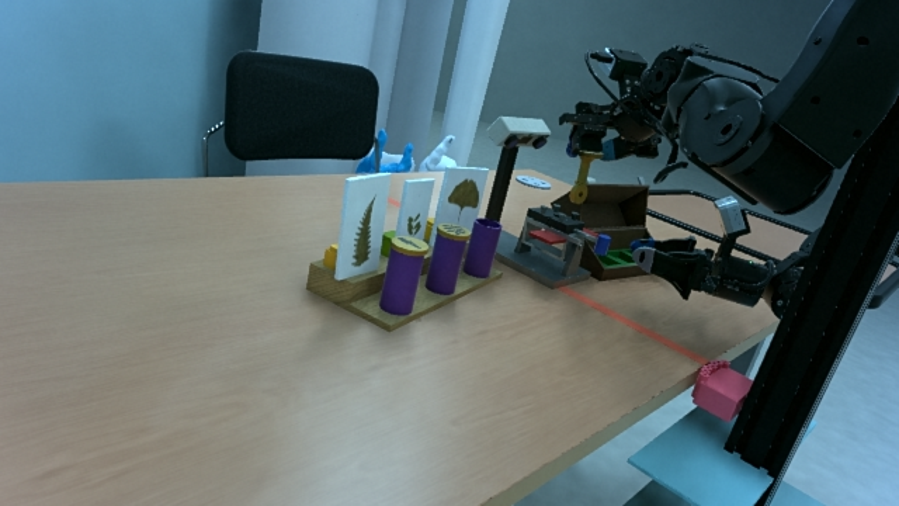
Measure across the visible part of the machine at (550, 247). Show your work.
Physical span ≈ 10.3 cm
Endpoints: (533, 280), (567, 216)
Apparent span = √((567 - 533)² + (280 - 216)²) = 72 px
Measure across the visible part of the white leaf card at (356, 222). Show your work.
Physical span ≈ 10.8 cm
Endpoints: (349, 276), (363, 176)
Apparent span = √((363 - 349)² + (276 - 176)²) = 101 px
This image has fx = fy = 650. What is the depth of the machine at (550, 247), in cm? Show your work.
Distance from the camera = focal length · physical span / apparent span = 650 · 10.3 / 72 = 93.0 cm
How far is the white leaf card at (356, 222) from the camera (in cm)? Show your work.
Distance from the camera = focal length · physical span / apparent span = 650 · 10.8 / 101 = 69.5 cm
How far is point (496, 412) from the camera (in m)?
0.564
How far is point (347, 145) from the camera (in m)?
1.771
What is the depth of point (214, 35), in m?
2.027
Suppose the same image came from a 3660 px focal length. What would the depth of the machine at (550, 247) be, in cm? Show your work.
Distance from the camera = focal length · physical span / apparent span = 3660 · 10.3 / 72 = 523.6 cm
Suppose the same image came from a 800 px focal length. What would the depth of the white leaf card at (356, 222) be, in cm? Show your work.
Distance from the camera = focal length · physical span / apparent span = 800 · 10.8 / 101 = 85.5 cm
